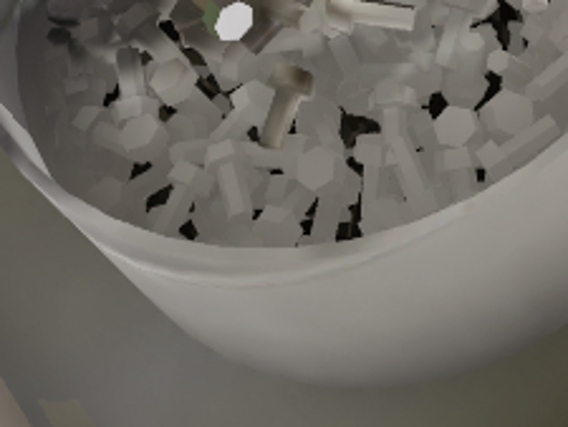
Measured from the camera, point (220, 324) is 21 centimeters away.
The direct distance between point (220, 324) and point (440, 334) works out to 3 centimeters.
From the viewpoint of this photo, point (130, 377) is 23 centimeters away.
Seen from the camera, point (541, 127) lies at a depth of 20 centimeters.
